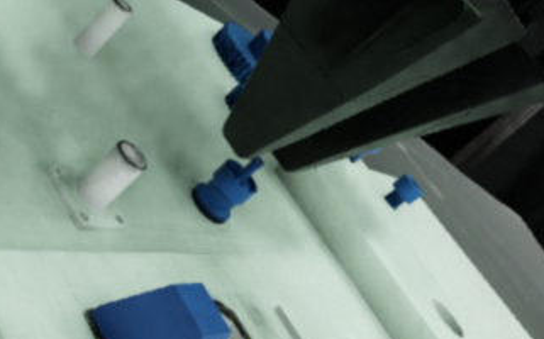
point (122, 209) depth ... 6.9 in
the small blue cylinder at (229, 182) depth from viewpoint ... 8.1 in
deeper object, the small blue screw at (409, 187) vs the blue block at (182, 329) ... The small blue screw
